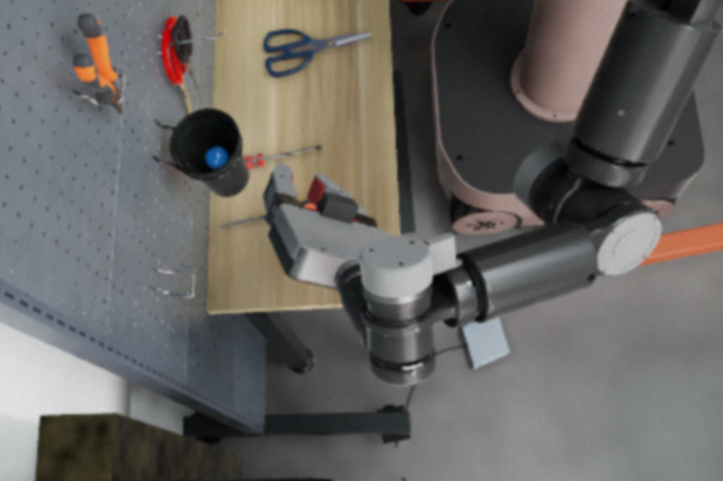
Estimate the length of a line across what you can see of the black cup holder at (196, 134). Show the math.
Physical size ≈ 9.0 cm
Edges: (171, 143), (240, 143)
Size in pixels = 240 - 171 = 69 px
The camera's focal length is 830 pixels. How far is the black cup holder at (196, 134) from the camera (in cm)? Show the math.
Depth = focal length · physical size / size in pixels = 830 · 9.0 / 69 = 108.3 cm
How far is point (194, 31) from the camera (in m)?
1.293
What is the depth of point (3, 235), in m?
0.670
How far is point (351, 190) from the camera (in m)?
1.295
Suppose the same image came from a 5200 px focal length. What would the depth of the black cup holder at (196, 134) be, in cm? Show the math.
Depth = focal length · physical size / size in pixels = 5200 · 9.0 / 69 = 678.3 cm
